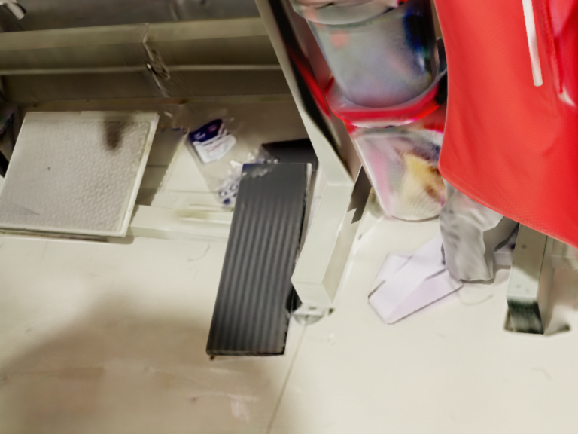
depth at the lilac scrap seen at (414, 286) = 1.19 m
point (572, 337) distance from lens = 1.08 m
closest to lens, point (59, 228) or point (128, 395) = Point (128, 395)
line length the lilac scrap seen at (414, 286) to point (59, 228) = 0.57 m
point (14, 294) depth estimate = 1.42 m
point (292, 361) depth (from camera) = 1.18 m
